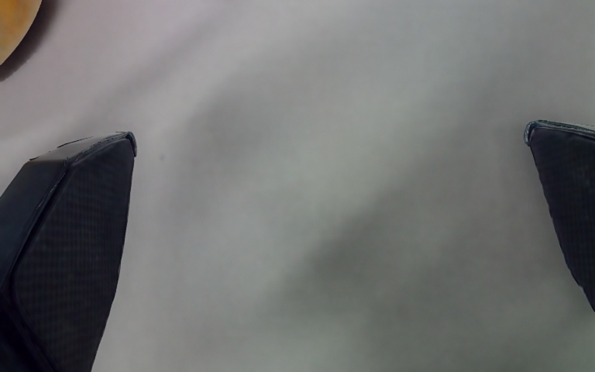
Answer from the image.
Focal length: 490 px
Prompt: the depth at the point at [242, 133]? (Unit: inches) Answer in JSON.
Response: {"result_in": 5.1}

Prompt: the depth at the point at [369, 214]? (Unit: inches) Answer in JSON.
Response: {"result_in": 5.0}

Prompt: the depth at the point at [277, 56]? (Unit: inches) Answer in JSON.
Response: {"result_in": 5.2}

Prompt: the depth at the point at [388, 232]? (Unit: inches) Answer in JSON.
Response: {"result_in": 5.0}

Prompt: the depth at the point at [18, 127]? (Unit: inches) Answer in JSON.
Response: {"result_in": 5.2}

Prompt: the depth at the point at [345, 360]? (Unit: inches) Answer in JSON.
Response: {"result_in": 4.9}

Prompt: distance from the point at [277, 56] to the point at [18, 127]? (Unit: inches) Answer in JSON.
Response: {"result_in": 2.8}

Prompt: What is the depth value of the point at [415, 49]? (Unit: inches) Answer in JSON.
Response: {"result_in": 5.2}

